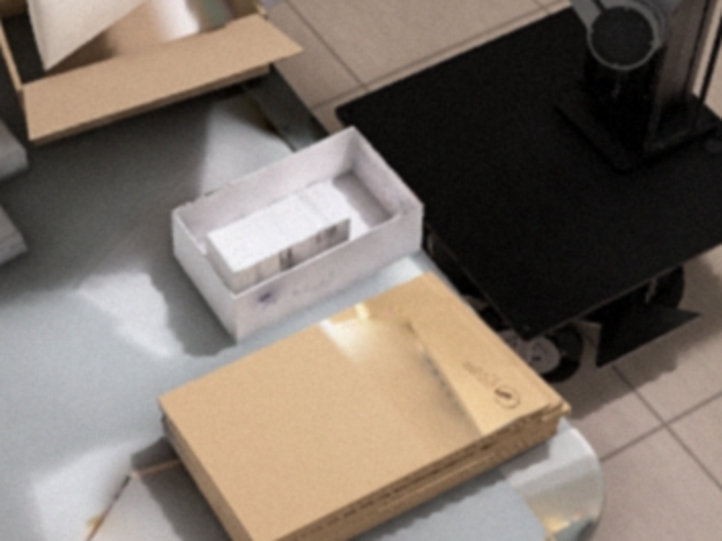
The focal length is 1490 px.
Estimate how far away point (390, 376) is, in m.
1.243
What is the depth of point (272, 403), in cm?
123.3
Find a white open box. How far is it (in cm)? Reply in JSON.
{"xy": [357, 178], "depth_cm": 147.3}
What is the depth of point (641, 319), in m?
2.256
